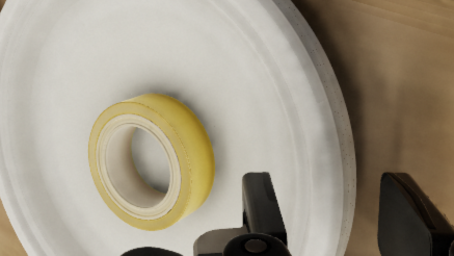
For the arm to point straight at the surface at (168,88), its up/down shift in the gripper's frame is 1.6 cm up.
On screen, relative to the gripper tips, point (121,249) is lower.
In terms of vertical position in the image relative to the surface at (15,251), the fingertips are further up.
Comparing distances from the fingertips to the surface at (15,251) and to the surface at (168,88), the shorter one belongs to the surface at (168,88).
